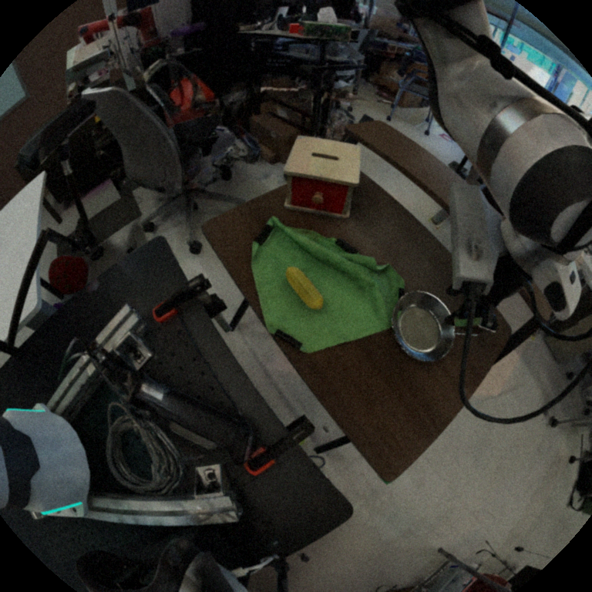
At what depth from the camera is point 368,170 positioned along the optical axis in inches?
66.80

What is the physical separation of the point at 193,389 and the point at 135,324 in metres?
0.13

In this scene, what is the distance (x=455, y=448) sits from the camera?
0.92 m

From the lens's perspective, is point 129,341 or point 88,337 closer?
point 129,341

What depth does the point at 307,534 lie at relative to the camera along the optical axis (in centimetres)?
25.0

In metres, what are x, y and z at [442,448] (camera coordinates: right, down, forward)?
(0.710, 0.736, 0.928)

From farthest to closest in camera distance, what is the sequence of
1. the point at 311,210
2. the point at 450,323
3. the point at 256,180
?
1. the point at 256,180
2. the point at 311,210
3. the point at 450,323

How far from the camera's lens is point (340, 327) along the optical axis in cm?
43.4

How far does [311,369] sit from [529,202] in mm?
371

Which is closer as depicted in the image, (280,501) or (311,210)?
(280,501)

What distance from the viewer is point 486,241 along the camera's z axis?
0.610 ft

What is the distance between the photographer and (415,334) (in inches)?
17.08

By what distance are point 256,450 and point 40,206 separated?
106.2 centimetres

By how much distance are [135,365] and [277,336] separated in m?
0.24

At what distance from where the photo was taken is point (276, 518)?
261 millimetres

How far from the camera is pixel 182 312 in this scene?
1.271ft

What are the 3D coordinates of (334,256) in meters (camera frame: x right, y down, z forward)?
(0.071, -0.072, 0.455)
